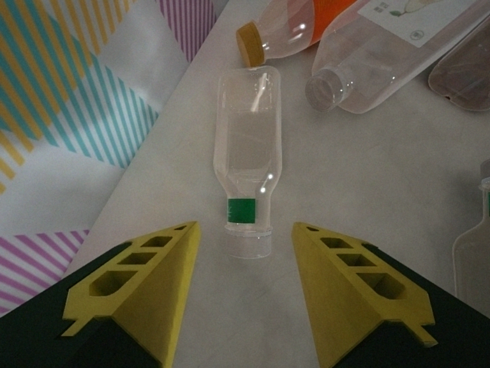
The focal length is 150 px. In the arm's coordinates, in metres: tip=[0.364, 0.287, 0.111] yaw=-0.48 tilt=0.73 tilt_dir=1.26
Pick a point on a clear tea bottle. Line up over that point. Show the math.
Clear tea bottle: pixel (244, 107)
Spot straight below the gripper: (249, 225)
Gap right in the image ≈ -0.002 m
Gap up in the image ≈ 0.096 m
Image right, in the arm's axes = (cos(yaw), sin(yaw)) = (cos(-0.48), sin(-0.48)) = (0.887, -0.462)
Image up, in the arm's axes = (-sin(yaw), cos(yaw)) = (0.462, 0.887)
Move = gap right · image right + gap up · image up = -0.002 · (0.887, -0.462) + 0.096 · (0.462, 0.887) = (0.043, 0.086) m
New position = tip + move = (0.364, 0.287) + (0.043, 0.086) = (0.407, 0.373) m
Distance to move = √(0.043² + 0.086²) = 0.096 m
Lined up to begin with (within 0.02 m)? 0.096 ≥ 0.02, so no
